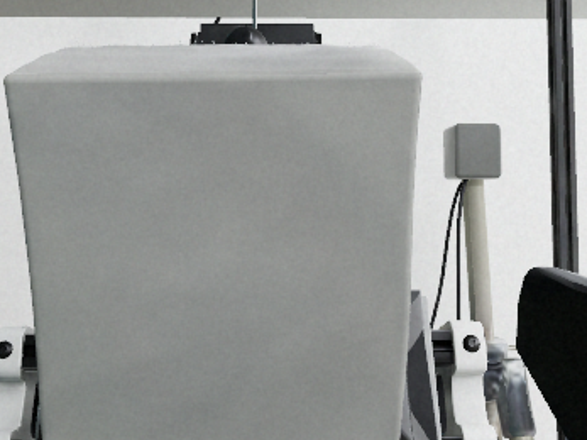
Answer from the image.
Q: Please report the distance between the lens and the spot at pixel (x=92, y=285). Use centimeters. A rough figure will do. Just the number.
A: 10
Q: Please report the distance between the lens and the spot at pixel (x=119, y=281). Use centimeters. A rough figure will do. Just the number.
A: 10
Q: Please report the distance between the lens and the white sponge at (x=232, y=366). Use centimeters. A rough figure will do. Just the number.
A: 11
